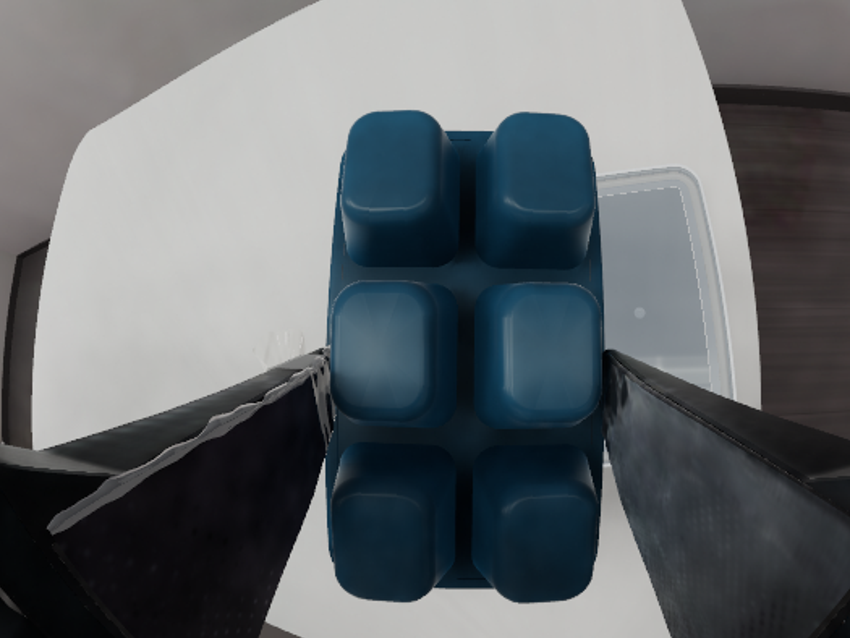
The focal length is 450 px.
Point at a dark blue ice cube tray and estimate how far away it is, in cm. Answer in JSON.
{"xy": [483, 230], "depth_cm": 9.4}
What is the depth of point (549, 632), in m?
0.156
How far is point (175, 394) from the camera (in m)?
0.251
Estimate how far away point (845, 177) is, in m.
0.644
